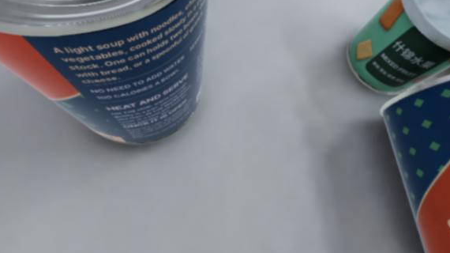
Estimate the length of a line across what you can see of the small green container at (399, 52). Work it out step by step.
True size ≈ 6.0 cm
Edge pixels: (367, 22), (426, 78)
Apparent size = √((426 − 367)² + (78 − 22)²) = 81 px
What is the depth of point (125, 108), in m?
0.097
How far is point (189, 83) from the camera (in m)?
0.113
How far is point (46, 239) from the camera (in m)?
0.130
